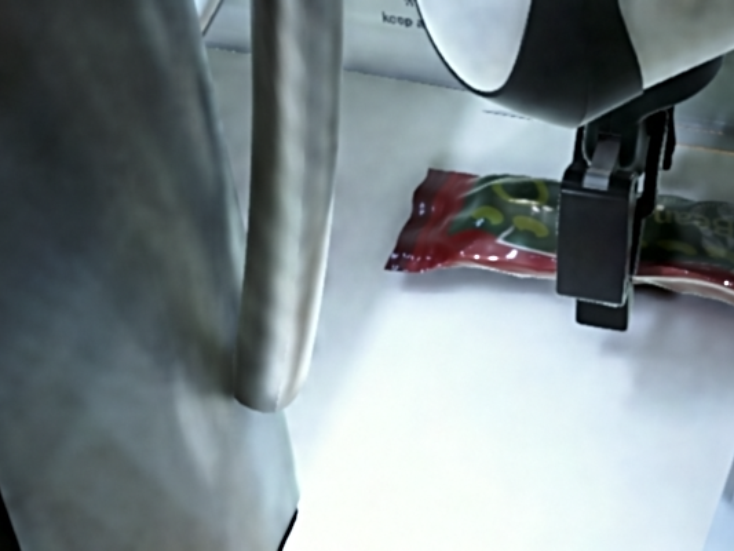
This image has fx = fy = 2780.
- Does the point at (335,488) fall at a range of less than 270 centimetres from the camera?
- yes
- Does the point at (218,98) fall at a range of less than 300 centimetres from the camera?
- yes
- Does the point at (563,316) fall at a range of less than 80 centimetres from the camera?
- no
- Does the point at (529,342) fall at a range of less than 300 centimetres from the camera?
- yes
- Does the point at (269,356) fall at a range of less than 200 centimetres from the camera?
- yes
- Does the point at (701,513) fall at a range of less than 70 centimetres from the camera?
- no
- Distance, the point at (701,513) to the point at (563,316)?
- 11.9 centimetres
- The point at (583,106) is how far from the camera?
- 87.6 centimetres
